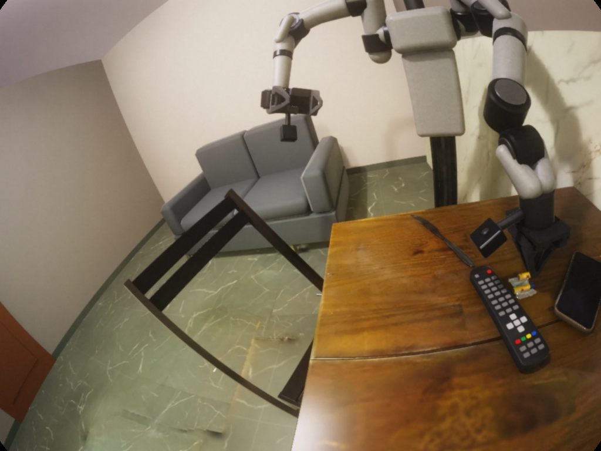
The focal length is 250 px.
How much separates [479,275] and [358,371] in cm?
24.7

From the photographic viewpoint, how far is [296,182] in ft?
6.04

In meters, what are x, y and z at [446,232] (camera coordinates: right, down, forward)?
(0.308, 0.014, 0.478)

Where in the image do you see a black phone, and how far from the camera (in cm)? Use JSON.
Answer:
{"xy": [571, 299], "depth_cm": 22.3}

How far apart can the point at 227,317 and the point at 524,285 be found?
1.57 m

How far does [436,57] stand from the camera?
554 mm

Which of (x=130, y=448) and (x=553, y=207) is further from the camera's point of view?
(x=130, y=448)

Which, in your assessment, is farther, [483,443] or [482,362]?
[482,362]

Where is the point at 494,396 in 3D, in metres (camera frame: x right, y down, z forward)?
(0.242, 0.213, 0.201)

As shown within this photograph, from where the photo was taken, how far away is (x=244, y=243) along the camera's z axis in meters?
1.93

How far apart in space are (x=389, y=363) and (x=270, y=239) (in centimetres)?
60.5

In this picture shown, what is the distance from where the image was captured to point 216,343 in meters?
1.36

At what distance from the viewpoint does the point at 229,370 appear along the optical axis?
58.1cm

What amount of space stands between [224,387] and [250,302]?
600mm

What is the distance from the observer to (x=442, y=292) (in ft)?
1.21

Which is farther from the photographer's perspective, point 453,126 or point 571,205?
point 453,126

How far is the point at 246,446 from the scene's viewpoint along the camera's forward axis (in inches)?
31.38

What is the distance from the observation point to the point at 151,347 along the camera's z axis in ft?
4.73
